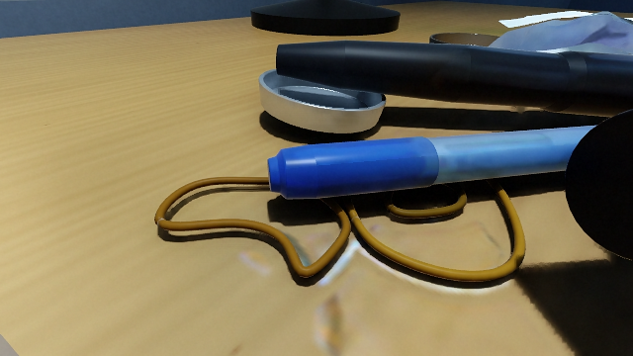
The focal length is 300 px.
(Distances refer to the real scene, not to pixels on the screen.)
The distance separating pixel (489, 274) and pixel (545, 214) is roughly 2.7 cm.
Pixel (545, 214) appears at a camera distance of 6.1 cm.
In terms of distance to the camera, between pixel (276, 307) and pixel (90, 144) the larger belongs to pixel (90, 144).
Pixel (511, 77) appears at a camera distance of 8.5 cm.
Pixel (556, 179) has a depth from the camera of 7.2 cm.
The distance of pixel (90, 144) from pixel (159, 2) is about 26.5 cm.
